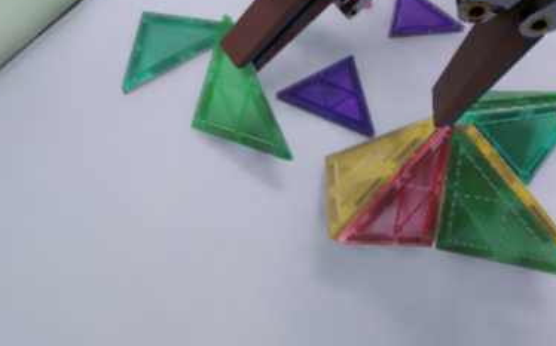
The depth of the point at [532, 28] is 10.5cm.
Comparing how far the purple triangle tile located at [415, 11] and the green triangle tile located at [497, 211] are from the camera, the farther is the purple triangle tile.
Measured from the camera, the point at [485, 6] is 10.0cm away.
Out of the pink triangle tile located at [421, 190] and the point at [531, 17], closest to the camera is the point at [531, 17].
